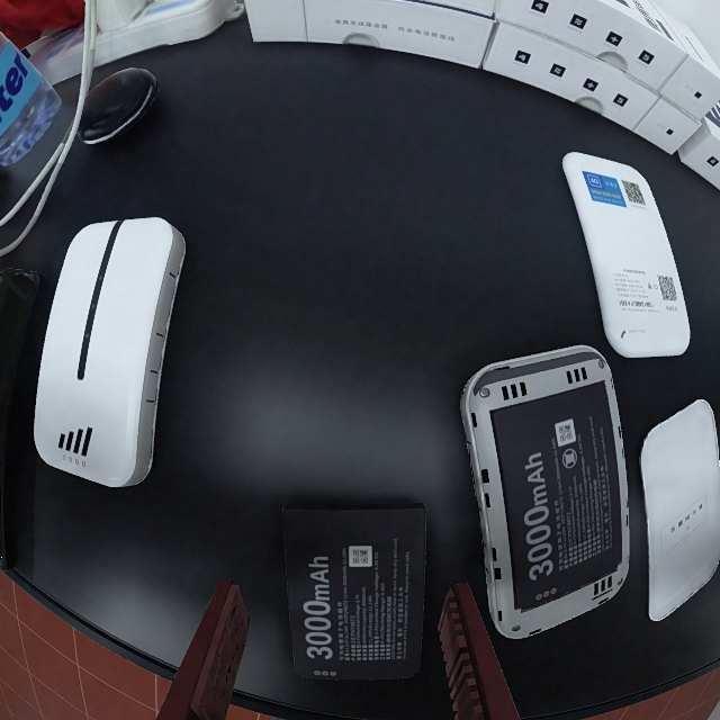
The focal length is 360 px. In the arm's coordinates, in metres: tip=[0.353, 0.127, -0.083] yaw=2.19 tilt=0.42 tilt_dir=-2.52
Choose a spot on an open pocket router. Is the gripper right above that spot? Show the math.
Open pocket router: pixel (547, 380)
Spot straight below the gripper: (345, 591)
Error right in the picture ≈ 0.067 m
Error up in the picture ≈ 0.072 m
Picture right, in the arm's axes = (cos(yaw), sin(yaw)) = (cos(2.19), sin(2.19)) = (-0.580, 0.814)
Picture up, in the arm's axes = (-sin(yaw), cos(yaw)) = (-0.814, -0.580)
Move = error right * picture right + error up * picture up = 0.067 * (-0.580, 0.814) + 0.072 * (-0.814, -0.580) = (-0.097, 0.013) m
New position = tip + move = (0.353, 0.127) + (-0.097, 0.013) = (0.256, 0.140) m
Distance to move = sqrt((-0.097)^2 + 0.013^2) = 0.098 m
Lined up (within 0.02 m)? 0.098 >= 0.02, so no
